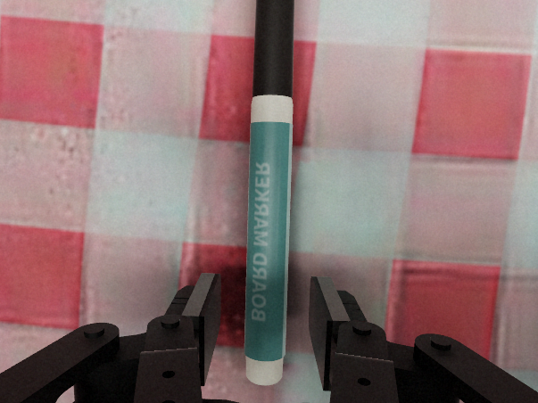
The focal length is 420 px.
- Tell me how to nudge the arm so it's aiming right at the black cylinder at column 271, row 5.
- 0.1 inches right and 4.1 inches up.
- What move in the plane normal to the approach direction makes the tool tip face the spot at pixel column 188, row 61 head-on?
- Needs 1.2 inches left and 3.5 inches up to point at the spot at pixel column 188, row 61.
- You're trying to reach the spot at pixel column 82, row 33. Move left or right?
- Going by the photo, left.
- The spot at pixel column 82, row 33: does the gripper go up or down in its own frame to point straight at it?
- To aim directly at the spot at pixel column 82, row 33, the end effector must shift, in its own frame, up.
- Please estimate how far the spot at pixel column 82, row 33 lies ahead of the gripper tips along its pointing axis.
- Close to 1.2 inches.
